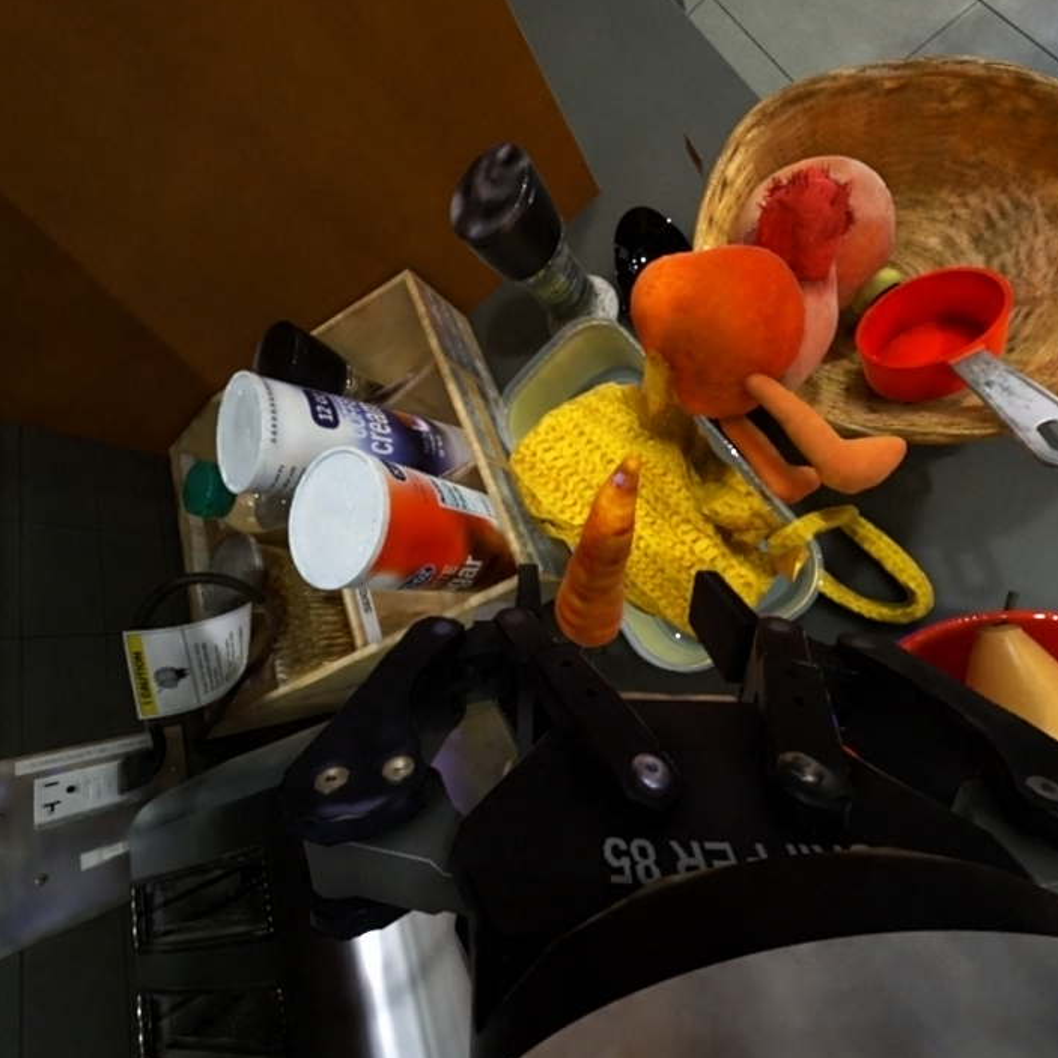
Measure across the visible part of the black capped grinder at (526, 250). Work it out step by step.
Actual size ≈ 5.2 cm
Endpoints: (495, 271), (564, 227)
Apparent size = √((564 − 495)² + (271 − 227)²) = 82 px
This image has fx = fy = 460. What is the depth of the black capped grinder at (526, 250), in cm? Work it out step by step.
Depth = focal length × actual size / apparent size = 460 × 5.2 / 82 = 29.2 cm
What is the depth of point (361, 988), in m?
0.187
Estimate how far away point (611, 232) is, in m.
0.394
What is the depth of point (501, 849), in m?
0.066
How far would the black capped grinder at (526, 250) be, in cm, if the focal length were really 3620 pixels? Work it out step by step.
Depth = focal length × actual size / apparent size = 3620 × 5.2 / 82 = 229.6 cm
